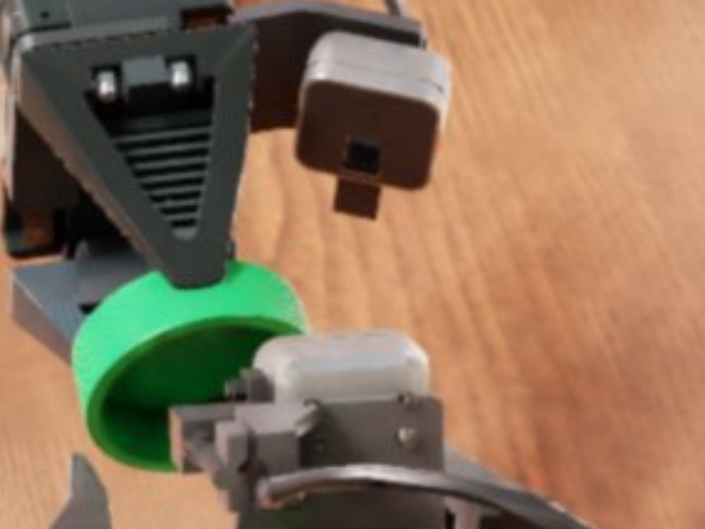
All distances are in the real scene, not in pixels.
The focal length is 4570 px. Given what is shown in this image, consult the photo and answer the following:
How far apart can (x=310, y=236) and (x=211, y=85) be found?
331 millimetres

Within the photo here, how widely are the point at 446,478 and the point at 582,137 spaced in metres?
0.607

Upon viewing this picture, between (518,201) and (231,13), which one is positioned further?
(518,201)

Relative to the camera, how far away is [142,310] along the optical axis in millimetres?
1252

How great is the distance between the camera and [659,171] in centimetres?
163.9

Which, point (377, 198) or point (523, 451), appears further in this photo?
point (523, 451)

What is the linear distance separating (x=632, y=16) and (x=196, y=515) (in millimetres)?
321

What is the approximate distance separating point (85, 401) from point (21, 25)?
4.35 inches

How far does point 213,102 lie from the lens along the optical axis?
1.287 meters

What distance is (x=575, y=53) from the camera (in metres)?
1.696

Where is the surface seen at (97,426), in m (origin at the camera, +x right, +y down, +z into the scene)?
(-0.071, 0.045, 1.269)

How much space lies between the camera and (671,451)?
4.988 ft

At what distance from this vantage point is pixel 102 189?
1263mm

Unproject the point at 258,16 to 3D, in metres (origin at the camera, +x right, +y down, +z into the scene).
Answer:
(-0.027, -0.072, 1.331)

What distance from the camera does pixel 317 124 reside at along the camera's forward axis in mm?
1330

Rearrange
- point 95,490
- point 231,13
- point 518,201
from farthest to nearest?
1. point 518,201
2. point 231,13
3. point 95,490

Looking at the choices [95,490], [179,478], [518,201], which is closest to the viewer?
[95,490]

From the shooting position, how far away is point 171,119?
128.7 cm

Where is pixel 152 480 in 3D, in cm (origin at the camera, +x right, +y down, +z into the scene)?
(-6.6, 7.1, 150.8)

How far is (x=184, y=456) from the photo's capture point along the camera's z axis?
1.125 m

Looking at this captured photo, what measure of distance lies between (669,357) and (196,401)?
0.966 feet

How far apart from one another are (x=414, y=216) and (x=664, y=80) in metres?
0.124

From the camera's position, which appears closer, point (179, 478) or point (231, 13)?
point (231, 13)
